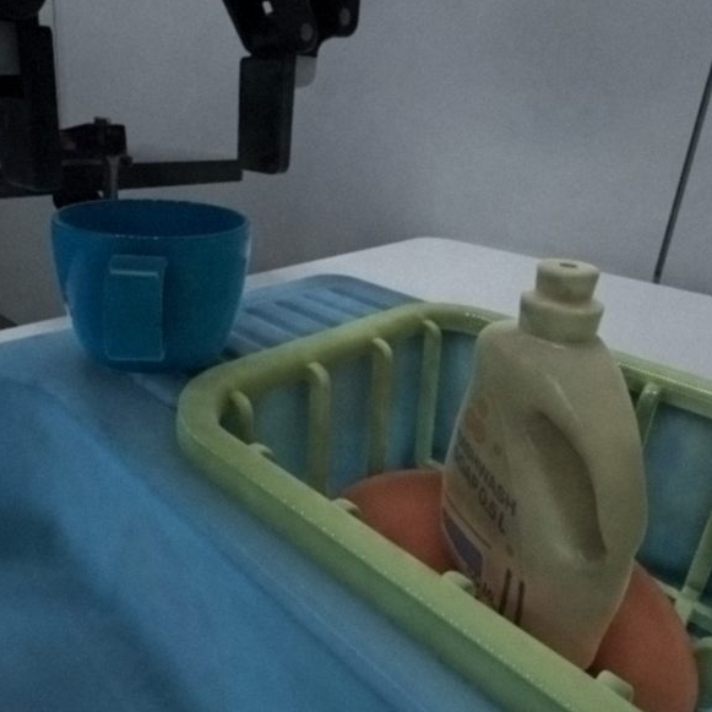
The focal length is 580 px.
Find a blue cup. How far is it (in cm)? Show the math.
Location: (188, 291)
Edge pixels: (60, 286), (243, 286)
Size in the image = 243 - 60 = 183 px
Actual size: about 5.1 cm
Distance from the camera = focal length * actual size / size in the image = 580 * 5.1 / 183 = 16.2 cm
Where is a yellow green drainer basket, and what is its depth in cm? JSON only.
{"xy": [351, 555], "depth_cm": 10.0}
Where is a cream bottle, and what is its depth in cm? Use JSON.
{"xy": [532, 560], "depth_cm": 13.8}
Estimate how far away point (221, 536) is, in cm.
11.2
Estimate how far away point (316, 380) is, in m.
0.17
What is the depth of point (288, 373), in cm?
17.1
